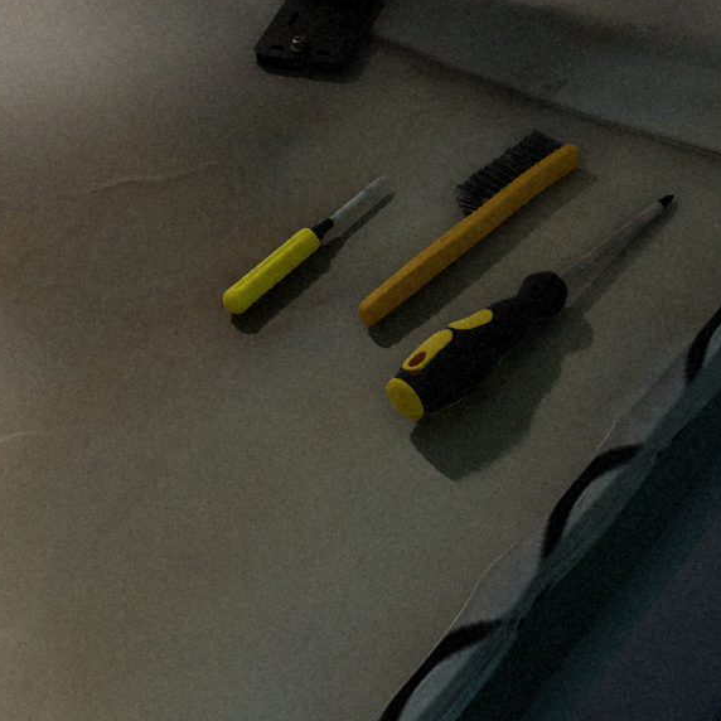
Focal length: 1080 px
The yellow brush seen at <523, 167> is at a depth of 622 mm.
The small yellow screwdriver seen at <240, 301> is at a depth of 585 mm.
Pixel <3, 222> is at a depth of 665 mm.
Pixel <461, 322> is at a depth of 527 mm.
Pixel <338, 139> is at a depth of 695 mm.
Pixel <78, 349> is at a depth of 587 mm.
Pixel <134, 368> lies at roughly 575 mm from the camera.
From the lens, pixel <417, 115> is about 703 mm away.
